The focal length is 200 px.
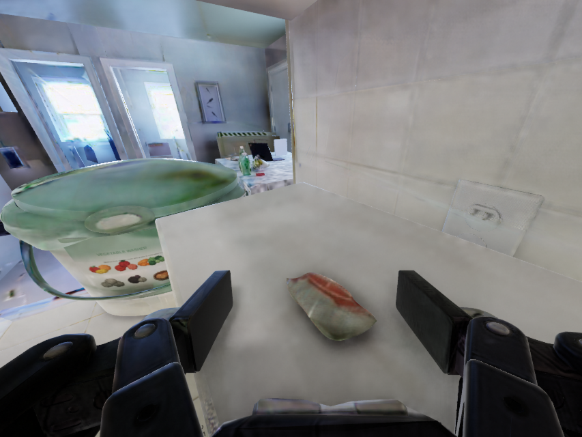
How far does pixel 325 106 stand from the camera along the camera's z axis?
398 millimetres

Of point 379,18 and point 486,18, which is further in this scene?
point 379,18

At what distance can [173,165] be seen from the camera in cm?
38.5

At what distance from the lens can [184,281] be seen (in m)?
0.149

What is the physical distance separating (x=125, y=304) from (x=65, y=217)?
160 millimetres

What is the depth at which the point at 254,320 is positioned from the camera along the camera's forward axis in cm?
11.6

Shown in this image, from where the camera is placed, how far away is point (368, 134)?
32.2 centimetres

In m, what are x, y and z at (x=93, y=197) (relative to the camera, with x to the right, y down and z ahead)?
(-0.262, -0.028, 0.294)

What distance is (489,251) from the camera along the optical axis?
0.152 m

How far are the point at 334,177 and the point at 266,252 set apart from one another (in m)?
0.304

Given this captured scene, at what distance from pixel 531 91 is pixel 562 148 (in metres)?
0.055

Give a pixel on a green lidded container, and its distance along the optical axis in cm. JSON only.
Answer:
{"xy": [26, 230], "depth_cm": 28.6}

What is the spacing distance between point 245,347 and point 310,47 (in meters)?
0.496

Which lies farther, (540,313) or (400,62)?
(400,62)

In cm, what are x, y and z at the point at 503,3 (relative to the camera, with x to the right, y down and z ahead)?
(18.7, -18.7, 16.2)

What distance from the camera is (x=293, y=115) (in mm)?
511

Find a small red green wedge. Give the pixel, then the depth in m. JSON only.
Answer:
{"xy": [321, 305], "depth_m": 0.111}

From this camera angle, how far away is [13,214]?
0.286 metres

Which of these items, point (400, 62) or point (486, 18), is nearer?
point (486, 18)
